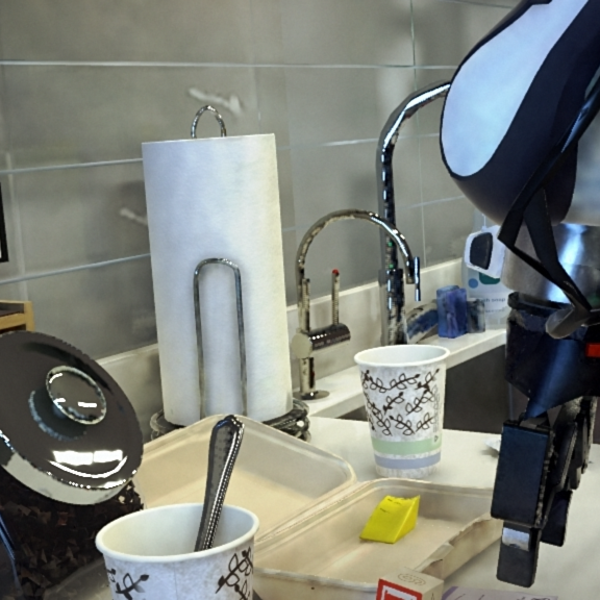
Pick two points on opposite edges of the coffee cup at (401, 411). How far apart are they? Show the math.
Physical span ~ 7.1 cm
Endpoints: (366, 411), (443, 411)
Span in the image = 443 - 366 = 77 px
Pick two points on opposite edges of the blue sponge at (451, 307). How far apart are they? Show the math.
Physical span ~ 8.1 cm
Endpoints: (451, 285), (452, 338)
Span in the image = sqrt((452 - 451)**2 + (338 - 285)**2) = 53 px
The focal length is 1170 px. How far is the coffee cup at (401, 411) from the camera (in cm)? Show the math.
Depth = focal length * physical span / span in the image = 1170 * 7.1 / 77 = 107.9 cm
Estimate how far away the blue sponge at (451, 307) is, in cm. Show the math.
Depth = focal length * physical span / span in the image = 1170 * 8.1 / 53 = 178.8 cm
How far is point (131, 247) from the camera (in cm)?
127.2
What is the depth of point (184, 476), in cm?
101.8
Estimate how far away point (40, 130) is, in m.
1.159
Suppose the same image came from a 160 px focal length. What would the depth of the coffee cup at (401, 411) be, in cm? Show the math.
Depth = focal length * physical span / span in the image = 160 * 7.1 / 77 = 14.8 cm
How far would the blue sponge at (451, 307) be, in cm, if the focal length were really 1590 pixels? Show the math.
Depth = focal length * physical span / span in the image = 1590 * 8.1 / 53 = 243.0 cm
